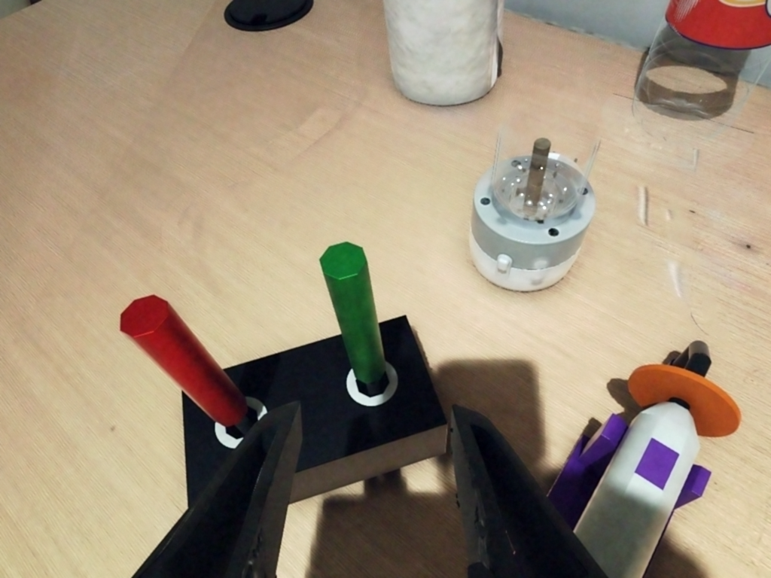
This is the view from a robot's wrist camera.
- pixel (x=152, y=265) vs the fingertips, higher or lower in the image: Higher.
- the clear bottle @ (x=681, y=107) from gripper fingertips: 28.1cm.
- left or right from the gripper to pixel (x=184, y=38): Left.
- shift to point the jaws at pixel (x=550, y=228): 7.7cm to the right / 1.8cm up.
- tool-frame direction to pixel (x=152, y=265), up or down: Down.
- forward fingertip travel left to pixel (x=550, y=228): 12.3cm.
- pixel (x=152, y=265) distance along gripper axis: 17.8cm.
